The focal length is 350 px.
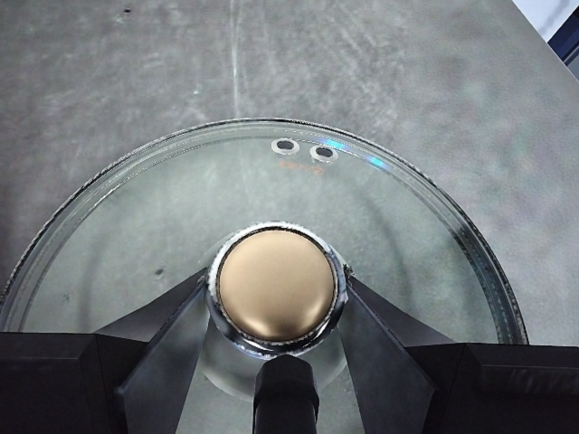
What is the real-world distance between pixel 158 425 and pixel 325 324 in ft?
0.17

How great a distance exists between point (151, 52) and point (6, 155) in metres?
0.13

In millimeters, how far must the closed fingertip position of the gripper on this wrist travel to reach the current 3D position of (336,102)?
188

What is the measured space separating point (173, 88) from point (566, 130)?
0.32 m

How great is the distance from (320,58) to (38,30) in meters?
0.23

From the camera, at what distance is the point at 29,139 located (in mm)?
242

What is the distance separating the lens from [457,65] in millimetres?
305

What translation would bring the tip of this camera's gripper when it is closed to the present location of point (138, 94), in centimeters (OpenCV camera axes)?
(-10.9, -11.8, 13.1)

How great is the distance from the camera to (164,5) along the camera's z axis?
310 millimetres

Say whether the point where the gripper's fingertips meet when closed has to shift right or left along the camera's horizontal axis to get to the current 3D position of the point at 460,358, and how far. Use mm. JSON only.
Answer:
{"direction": "right", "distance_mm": 36}

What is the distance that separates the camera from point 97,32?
0.29m

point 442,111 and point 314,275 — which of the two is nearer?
point 314,275

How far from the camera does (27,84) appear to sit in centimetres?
26.2

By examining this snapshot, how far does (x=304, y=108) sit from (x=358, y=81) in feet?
0.18

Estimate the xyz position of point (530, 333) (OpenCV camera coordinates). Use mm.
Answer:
(146, 70, 211)

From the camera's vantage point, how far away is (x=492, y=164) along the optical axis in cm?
26.3

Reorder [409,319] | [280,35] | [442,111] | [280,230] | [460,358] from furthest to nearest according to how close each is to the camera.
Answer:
1. [280,35]
2. [442,111]
3. [280,230]
4. [409,319]
5. [460,358]

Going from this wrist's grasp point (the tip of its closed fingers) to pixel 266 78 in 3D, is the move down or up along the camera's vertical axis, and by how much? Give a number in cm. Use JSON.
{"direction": "up", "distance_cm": 13.7}

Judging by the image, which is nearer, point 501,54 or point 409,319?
point 409,319

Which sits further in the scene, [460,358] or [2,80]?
[2,80]

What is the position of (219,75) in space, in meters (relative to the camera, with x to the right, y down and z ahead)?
(-0.056, -0.114, 0.280)

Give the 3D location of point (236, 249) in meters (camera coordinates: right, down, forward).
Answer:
(-0.018, 0.011, 0.116)

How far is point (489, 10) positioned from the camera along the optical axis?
0.34 metres

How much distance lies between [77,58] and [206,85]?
0.346 feet

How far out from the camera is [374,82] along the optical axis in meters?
0.29

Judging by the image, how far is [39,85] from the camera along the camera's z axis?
0.862ft

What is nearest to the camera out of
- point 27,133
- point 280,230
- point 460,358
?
point 460,358
